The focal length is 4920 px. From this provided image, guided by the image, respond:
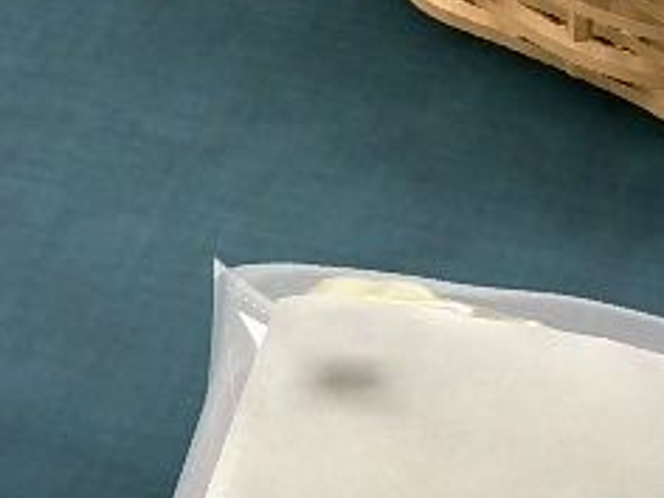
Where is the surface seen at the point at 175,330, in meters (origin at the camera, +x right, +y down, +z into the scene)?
(-0.020, 0.010, 0.617)

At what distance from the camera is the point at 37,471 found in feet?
1.95

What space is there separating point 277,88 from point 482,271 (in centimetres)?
4.6

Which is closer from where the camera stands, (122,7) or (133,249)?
(133,249)

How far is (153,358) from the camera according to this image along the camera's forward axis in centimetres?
61.2

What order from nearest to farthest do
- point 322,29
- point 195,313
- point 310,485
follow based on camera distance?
point 310,485 < point 195,313 < point 322,29

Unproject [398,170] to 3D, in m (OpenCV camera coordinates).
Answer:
(0.009, -0.010, 0.645)

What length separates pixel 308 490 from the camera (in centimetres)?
52.7

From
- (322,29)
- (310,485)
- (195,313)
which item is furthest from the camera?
(322,29)

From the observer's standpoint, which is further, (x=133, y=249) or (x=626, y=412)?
(x=133, y=249)

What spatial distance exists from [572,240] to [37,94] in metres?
0.07

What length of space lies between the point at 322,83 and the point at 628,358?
11.6 cm

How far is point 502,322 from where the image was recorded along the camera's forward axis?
56.0 cm

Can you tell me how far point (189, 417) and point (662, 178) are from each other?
0.08 m

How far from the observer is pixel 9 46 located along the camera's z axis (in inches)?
26.11

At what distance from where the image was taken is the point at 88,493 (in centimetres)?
59.2

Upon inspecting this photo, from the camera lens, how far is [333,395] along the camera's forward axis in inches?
21.39

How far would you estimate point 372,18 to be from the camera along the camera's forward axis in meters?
0.67

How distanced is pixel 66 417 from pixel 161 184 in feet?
0.16

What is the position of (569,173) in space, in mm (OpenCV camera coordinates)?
(31, -10, 647)

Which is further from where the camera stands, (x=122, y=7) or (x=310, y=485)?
(x=122, y=7)

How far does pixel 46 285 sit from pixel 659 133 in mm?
88

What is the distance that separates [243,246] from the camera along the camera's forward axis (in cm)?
63.1
